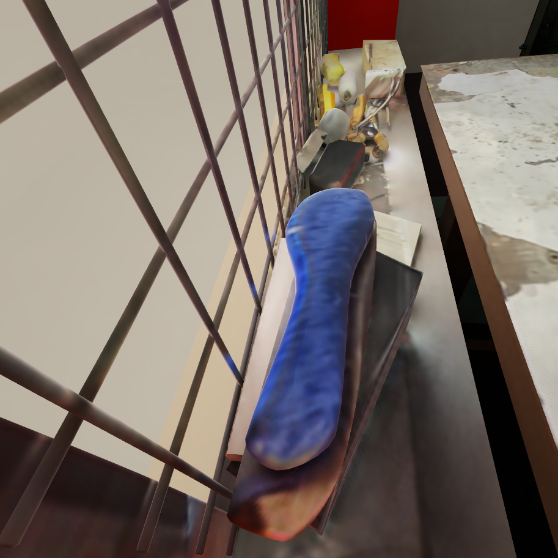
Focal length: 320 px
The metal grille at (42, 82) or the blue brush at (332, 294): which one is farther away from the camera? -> The blue brush sits farther back.
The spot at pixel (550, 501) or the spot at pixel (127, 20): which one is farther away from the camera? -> The spot at pixel (550, 501) sits farther back.
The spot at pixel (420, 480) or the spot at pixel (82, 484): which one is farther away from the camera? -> The spot at pixel (420, 480) sits farther back.
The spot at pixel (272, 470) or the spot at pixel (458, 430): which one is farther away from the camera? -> The spot at pixel (458, 430) sits farther back.
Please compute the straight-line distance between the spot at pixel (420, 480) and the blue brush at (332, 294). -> The distance is about 14.4 centimeters.
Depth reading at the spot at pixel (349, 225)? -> That's 19.2 centimeters.
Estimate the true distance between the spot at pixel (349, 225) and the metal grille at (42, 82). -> Around 15.5 centimeters, point to point.
